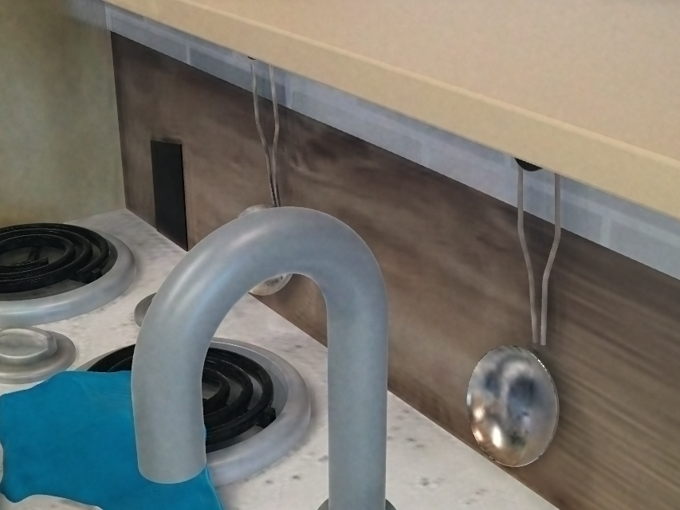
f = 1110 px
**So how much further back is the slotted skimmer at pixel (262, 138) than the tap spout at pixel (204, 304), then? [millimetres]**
324 mm.

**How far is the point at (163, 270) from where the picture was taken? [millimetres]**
732 mm.

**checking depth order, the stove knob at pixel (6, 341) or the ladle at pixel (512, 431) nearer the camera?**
The ladle.

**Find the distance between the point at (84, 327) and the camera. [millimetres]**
659 mm.

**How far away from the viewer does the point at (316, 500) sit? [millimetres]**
506 mm.

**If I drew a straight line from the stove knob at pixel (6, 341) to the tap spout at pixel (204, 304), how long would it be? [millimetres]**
357 mm.

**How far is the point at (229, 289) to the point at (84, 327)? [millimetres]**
384 mm.

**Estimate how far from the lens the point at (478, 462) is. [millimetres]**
532 mm.

